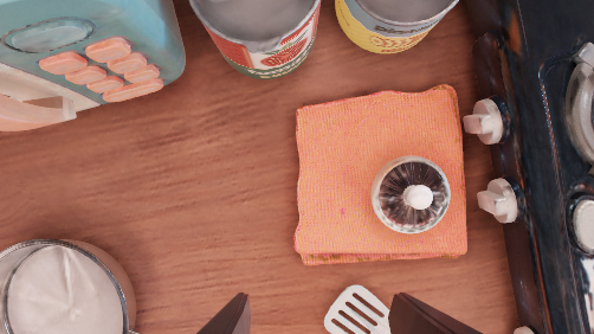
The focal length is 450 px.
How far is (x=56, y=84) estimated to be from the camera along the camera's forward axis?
0.230m

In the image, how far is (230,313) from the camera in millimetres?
91

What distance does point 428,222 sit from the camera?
0.262 m

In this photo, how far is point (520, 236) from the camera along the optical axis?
26.6 centimetres

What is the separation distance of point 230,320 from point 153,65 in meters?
0.188

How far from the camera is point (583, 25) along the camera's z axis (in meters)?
0.248

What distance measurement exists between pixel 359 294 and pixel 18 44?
22.5 cm

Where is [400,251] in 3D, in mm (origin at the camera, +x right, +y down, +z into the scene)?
(65, 53, 282)

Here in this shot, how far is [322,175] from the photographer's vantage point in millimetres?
283

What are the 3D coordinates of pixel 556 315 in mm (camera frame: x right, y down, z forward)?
(143, 82, 251)

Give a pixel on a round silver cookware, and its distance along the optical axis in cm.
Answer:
(78,299), 28.9 cm

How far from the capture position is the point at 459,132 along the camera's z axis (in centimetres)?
28.4

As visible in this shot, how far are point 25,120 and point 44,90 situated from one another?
0.091 ft

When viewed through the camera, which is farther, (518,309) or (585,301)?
(518,309)

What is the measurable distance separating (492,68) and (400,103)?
0.054 metres

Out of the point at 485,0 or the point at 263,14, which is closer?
the point at 263,14

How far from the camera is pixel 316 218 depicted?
28.2cm

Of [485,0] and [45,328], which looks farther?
[45,328]
